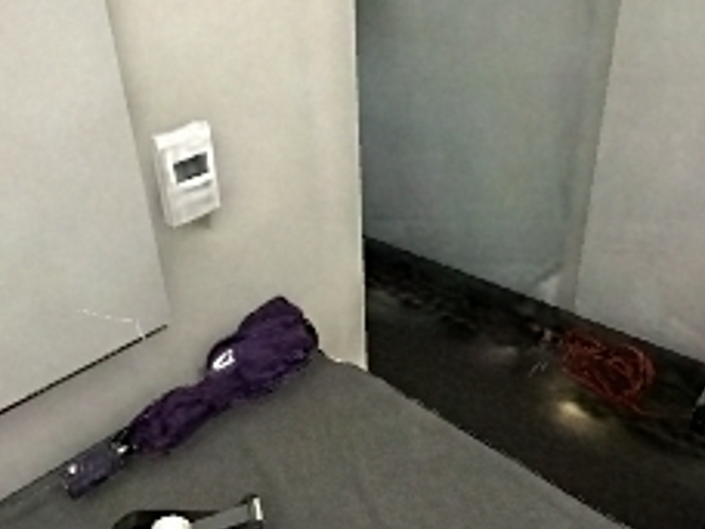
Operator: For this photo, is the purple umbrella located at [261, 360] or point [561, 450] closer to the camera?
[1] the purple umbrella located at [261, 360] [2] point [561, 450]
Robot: [1] the purple umbrella located at [261, 360]
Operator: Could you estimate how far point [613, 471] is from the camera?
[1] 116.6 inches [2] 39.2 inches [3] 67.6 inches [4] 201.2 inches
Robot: [3] 67.6 inches
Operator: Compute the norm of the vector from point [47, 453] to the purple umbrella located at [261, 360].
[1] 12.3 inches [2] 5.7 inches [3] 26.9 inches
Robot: [1] 12.3 inches
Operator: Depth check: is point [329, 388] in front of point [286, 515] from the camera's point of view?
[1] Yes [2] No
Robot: [2] No
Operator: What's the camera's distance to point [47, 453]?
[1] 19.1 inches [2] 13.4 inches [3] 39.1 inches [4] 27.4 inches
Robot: [4] 27.4 inches
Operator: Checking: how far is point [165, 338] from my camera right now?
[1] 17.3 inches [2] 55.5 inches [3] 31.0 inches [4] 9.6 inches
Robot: [3] 31.0 inches
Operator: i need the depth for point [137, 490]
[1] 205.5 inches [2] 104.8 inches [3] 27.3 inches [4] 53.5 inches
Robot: [3] 27.3 inches
